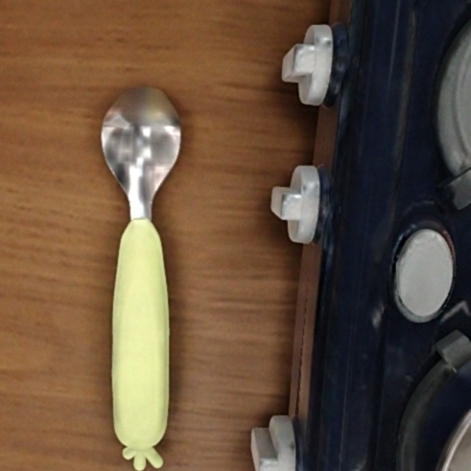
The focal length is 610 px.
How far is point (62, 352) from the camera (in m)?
0.245
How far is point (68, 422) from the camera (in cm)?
24.6
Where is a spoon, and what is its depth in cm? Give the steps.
Position in the image: (141, 323)
Edges: (141, 87), (141, 469)
Span in the image = 469 - 87 = 382 px
Actual span ≈ 14.6 cm
Depth = focal length × actual span / span in the image = 610 × 14.6 / 382 = 23.3 cm
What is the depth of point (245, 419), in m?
0.244
